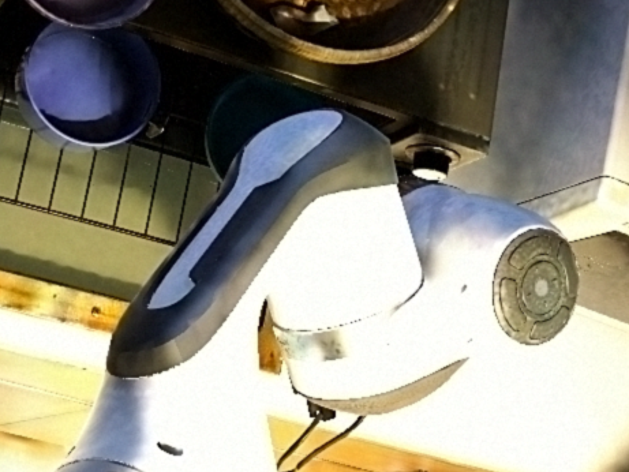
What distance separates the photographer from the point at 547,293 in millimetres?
856

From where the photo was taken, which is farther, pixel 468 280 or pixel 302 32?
pixel 302 32

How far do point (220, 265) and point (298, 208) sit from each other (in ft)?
0.24

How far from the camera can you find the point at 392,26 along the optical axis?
1.13 meters

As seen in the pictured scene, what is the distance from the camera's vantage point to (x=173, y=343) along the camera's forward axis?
2.286ft

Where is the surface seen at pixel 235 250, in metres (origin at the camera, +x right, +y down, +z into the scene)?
(-0.041, 0.007, 0.746)

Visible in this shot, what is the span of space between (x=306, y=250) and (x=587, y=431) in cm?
72.2

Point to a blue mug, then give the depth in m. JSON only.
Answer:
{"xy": [98, 94], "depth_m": 1.141}

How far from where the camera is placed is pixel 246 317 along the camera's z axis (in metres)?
0.73

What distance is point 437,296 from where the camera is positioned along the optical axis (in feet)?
2.79

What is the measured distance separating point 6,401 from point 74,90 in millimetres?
630

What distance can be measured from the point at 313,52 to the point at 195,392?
16.48 inches

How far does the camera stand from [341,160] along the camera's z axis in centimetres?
81.8

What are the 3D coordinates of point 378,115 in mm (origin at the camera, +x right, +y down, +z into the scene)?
(53, -99, 1194)

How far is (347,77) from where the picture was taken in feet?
3.69

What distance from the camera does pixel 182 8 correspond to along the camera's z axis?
1072 mm

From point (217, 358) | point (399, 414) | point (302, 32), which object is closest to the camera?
point (217, 358)

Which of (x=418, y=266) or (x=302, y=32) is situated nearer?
(x=418, y=266)
